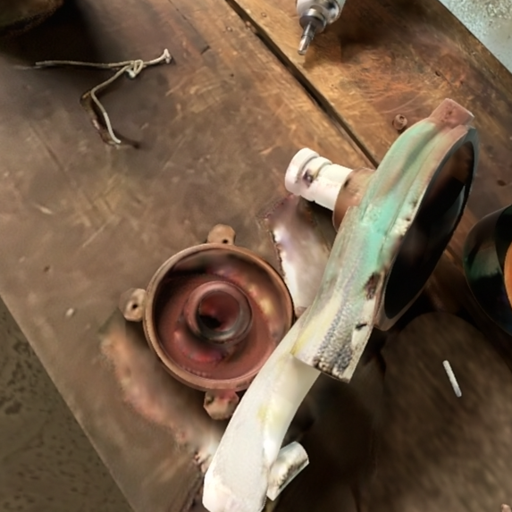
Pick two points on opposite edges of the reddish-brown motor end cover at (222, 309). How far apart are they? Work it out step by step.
Real span ≈ 13.2 cm
Opposite edges: (163, 368), (270, 264)
Apparent span = √((270 − 163)² + (368 − 264)²) = 149 px
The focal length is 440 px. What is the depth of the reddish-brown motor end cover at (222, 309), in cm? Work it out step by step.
Distance from the camera = focal length × real span ÷ apparent span = 440 × 13.2 ÷ 149 = 39.0 cm
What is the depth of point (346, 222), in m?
0.348
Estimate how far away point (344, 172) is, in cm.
44.5
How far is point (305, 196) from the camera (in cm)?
46.5
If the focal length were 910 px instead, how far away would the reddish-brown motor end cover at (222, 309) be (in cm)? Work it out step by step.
Distance from the camera = focal length × real span ÷ apparent span = 910 × 13.2 ÷ 149 = 80.6 cm
